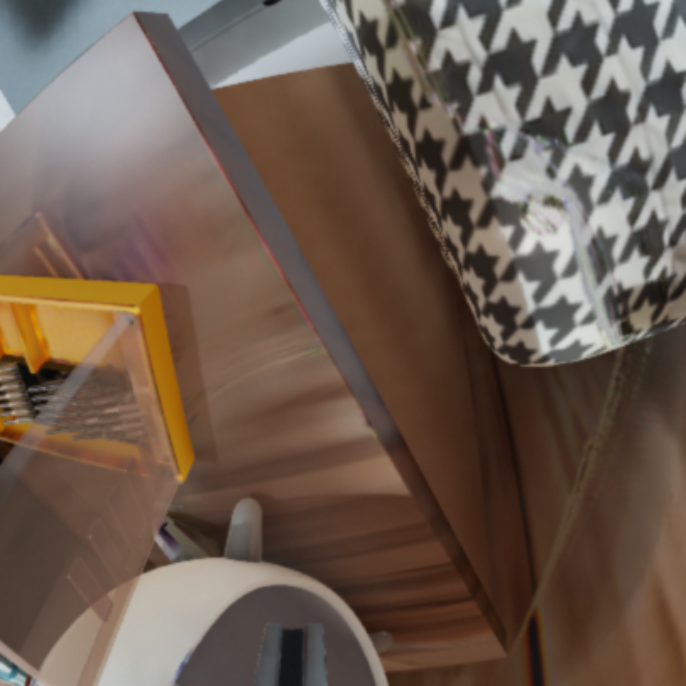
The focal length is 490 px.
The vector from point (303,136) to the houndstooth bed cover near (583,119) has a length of 17 centimeters.
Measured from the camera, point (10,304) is 17 centimeters away.
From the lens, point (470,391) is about 62 centimeters away.
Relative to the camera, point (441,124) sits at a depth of 25 centimeters.
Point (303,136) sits 29 centimeters from the camera.
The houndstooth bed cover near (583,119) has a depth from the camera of 22 centimeters.
